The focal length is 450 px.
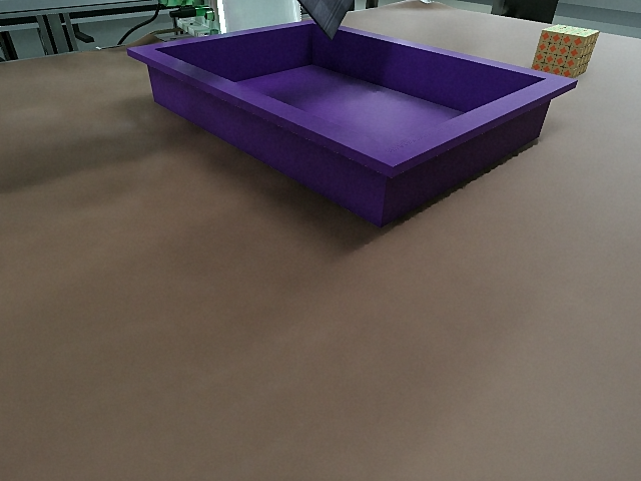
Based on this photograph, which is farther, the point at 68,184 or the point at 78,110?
the point at 78,110

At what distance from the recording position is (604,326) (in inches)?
10.02

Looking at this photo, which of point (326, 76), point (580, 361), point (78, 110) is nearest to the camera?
point (580, 361)

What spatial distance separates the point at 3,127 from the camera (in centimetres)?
46.4

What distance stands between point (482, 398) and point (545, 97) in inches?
11.81

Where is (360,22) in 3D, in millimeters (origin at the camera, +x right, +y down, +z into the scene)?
(85, -466, 956)

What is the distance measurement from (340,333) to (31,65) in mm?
660

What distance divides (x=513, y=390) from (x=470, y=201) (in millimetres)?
180

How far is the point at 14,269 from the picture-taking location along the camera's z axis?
28.4 cm

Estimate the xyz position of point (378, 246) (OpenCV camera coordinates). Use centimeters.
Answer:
(4.0, 0.4, 31.2)

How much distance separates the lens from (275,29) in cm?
59.7

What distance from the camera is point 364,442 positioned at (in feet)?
0.641

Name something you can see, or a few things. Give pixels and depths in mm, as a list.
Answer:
- tub [312,99]: 541 mm
- beige puzzle cube [552,54]: 647 mm

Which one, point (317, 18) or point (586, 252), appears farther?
point (317, 18)

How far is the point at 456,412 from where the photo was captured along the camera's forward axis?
0.208 metres

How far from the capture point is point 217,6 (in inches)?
25.36

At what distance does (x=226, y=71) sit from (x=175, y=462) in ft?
1.639

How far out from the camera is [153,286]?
10.78 inches
